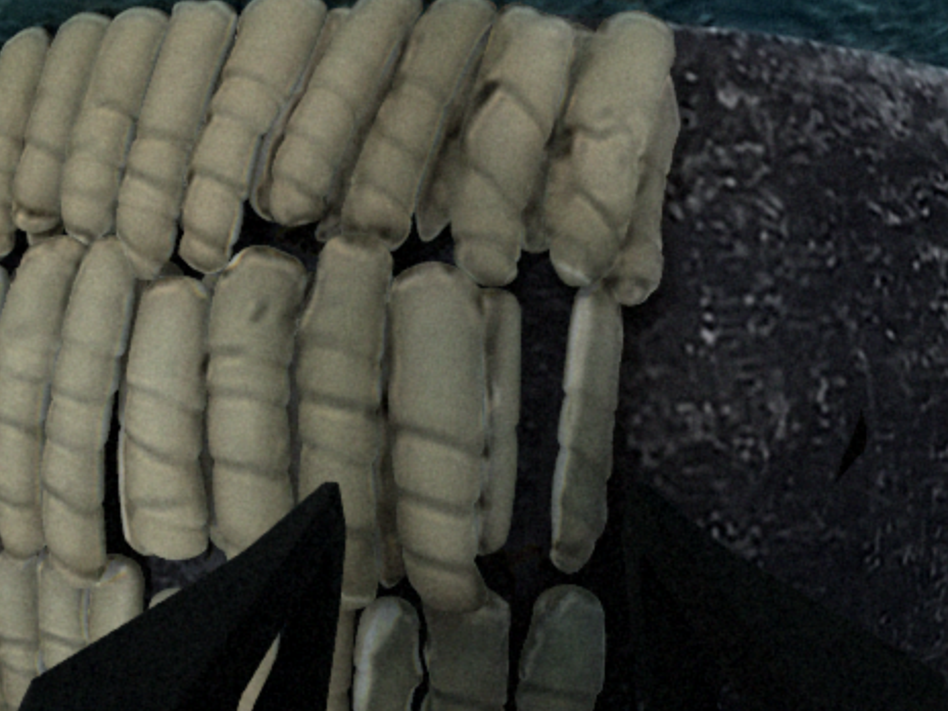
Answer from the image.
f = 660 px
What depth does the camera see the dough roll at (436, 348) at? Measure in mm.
Roughly 161 mm from the viewpoint.
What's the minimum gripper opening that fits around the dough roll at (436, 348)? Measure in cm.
2.3 cm, roughly.
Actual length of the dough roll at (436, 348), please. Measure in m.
Best guess, 0.088 m.
